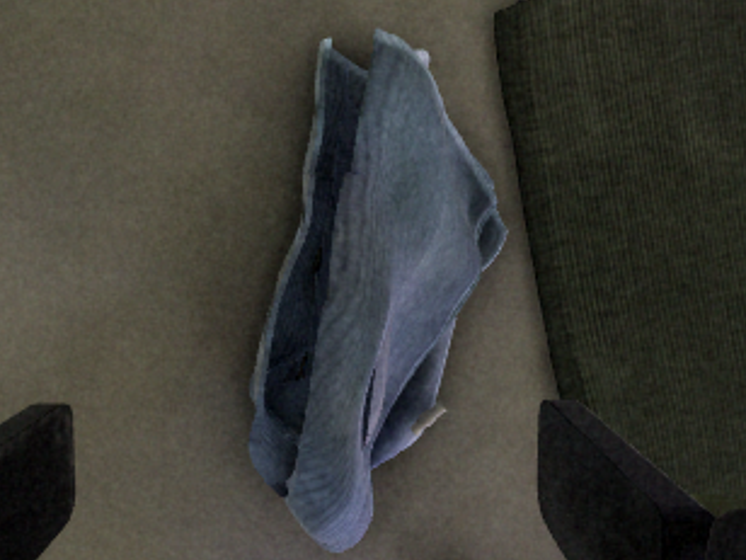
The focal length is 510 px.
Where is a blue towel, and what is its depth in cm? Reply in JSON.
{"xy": [400, 168], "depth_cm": 16.8}
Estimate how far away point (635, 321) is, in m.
0.224
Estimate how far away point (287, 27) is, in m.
0.200
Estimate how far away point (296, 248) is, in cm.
17.7
